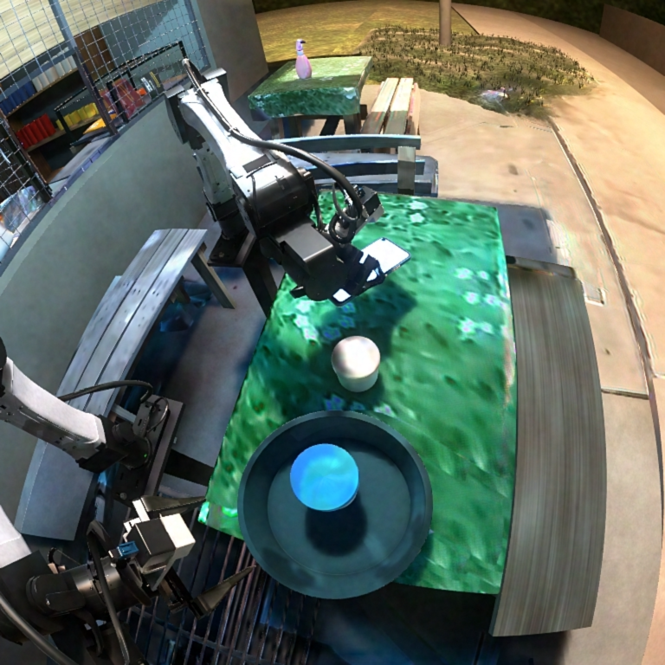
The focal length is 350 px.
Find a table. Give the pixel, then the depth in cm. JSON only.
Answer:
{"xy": [274, 101], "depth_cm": 135.2}

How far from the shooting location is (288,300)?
2.248 feet

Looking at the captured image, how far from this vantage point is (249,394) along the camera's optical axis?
1.930 ft

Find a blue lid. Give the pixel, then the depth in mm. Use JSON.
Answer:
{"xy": [333, 482], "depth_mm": 390}

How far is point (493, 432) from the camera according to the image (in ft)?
1.634

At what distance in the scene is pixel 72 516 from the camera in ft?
3.166

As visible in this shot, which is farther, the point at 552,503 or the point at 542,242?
the point at 542,242

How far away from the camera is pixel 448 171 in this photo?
1.876 meters

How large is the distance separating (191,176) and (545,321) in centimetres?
178.4

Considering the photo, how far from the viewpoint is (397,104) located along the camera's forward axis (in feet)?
4.959

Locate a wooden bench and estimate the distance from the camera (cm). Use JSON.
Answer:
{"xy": [140, 297], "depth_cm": 103.7}

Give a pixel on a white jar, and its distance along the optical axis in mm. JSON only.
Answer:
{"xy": [347, 354], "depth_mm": 530}

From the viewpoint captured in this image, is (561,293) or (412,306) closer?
(412,306)

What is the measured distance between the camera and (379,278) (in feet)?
1.783

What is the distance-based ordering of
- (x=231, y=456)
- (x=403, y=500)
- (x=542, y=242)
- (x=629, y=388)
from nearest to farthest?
1. (x=403, y=500)
2. (x=231, y=456)
3. (x=629, y=388)
4. (x=542, y=242)

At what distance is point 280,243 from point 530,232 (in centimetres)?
167.6

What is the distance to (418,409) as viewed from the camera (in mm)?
538

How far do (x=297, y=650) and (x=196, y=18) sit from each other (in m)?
2.864

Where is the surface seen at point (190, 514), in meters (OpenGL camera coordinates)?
(-0.654, -0.837, -1.341)

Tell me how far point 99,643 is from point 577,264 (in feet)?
6.621

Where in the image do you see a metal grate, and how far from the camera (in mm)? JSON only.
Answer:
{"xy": [201, 641], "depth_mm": 761}

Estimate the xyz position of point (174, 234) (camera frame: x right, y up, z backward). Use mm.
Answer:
(-604, 375, -1189)
